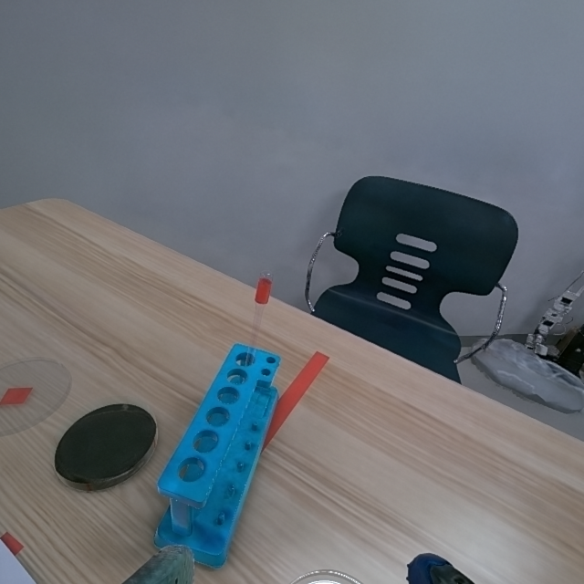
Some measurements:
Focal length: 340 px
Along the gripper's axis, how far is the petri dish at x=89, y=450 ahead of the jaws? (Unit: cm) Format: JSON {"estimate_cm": 18}
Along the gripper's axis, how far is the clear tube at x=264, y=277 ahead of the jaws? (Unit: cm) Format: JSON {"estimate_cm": 19}
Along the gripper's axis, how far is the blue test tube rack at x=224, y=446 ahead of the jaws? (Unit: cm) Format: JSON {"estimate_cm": 14}
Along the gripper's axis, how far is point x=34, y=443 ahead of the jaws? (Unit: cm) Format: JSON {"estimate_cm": 18}
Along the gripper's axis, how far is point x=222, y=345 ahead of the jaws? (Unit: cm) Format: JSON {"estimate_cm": 33}
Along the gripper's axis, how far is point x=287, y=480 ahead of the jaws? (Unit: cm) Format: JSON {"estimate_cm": 18}
